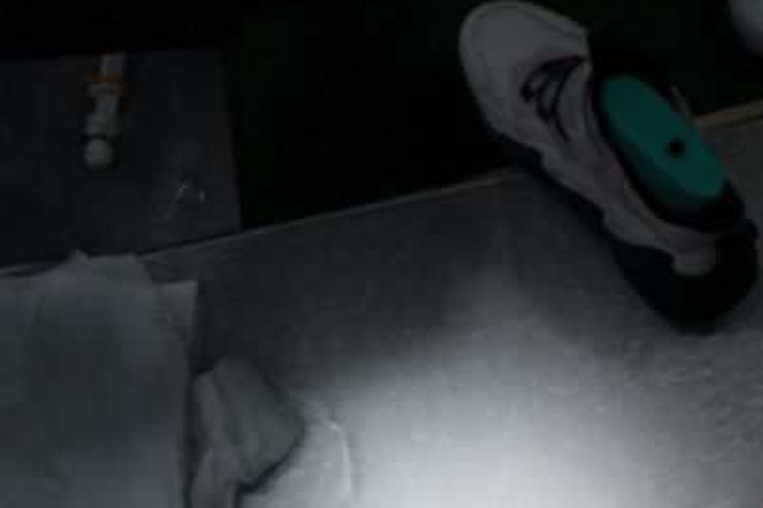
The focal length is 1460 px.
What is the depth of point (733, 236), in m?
0.827
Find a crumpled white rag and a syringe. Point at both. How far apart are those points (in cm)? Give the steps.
Crumpled white rag: at (255, 429), depth ≈ 89.6 cm
Syringe: at (101, 120), depth ≈ 100.5 cm
Difference in the image plane ≈ 22.8 cm
Depth difference = 100.5 − 89.6 = 10.9 cm
Distance = √(difference in the image plane² + depth difference²) = √(22.8² + 10.9²) = 25.3 cm
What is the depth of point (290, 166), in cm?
103.8
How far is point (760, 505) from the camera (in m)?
0.867
